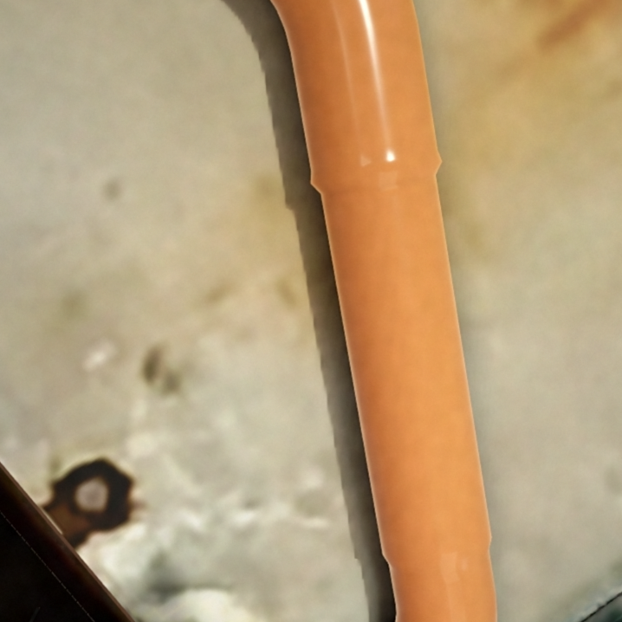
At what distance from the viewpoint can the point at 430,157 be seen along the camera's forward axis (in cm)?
19.4

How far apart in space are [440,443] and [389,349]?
2.1cm

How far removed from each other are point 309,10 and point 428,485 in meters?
0.091

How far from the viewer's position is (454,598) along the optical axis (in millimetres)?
204

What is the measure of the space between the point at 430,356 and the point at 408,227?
0.97 inches

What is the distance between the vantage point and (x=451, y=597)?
0.204 metres

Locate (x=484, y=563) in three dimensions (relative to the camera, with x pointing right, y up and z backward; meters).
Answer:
(0.035, -0.050, -0.208)

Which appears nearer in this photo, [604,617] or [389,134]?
[389,134]

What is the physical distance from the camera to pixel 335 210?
0.196 meters

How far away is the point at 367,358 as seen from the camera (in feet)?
0.653

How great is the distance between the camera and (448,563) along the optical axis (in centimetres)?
20.2

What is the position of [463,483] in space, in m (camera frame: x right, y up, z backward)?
(0.030, -0.034, -0.202)

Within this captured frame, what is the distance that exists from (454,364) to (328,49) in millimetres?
63

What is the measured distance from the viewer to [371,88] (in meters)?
0.187

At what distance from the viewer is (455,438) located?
0.200 m

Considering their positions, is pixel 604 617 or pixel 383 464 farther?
pixel 604 617

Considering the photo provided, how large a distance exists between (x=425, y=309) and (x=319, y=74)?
0.047 m

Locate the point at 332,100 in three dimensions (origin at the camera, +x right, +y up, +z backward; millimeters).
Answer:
(4, 38, -189)

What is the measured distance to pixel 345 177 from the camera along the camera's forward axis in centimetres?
19.1

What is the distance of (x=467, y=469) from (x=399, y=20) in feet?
0.282
